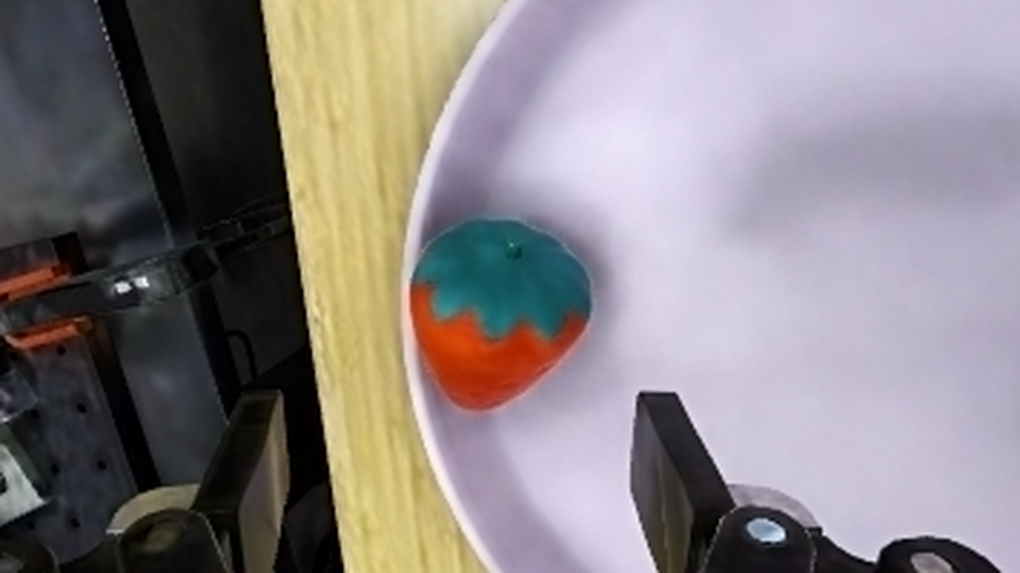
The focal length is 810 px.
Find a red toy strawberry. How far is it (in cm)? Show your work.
Pixel: (474, 307)
Endpoints: (428, 369), (558, 239)
Span in pixels = √((558 - 428)² + (369 - 239)²) = 184 px
Real span ≈ 4.6 cm
Distance = focal length × real span / span in pixels = 810 × 4.6 / 184 = 20.2 cm
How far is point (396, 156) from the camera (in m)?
0.228
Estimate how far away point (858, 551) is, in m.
0.214
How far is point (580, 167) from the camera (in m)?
0.209
